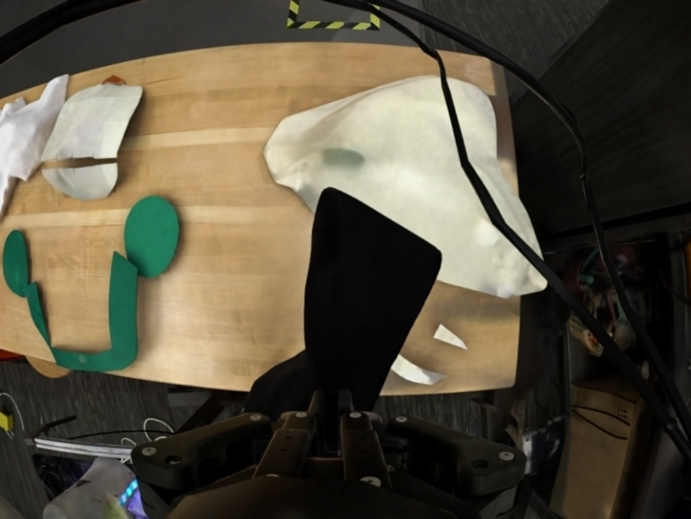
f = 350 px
### How much more depth does the spot at <330, 26> have than the spot at <362, 270>?
1.375 meters

### i need the depth for the green felt strap near <150, 231>
0.503 meters

### For this image, determine the depth of the spot at <75, 501>.
0.410 meters

### depth check: the spot at <387, 29> beyond the spot at <121, 76>? (yes/no)
yes

### If I'm looking through this camera, how far away is the spot at <636, 399>?
0.570 meters

### Distance of the spot at <482, 303> from the lens?
0.537 meters

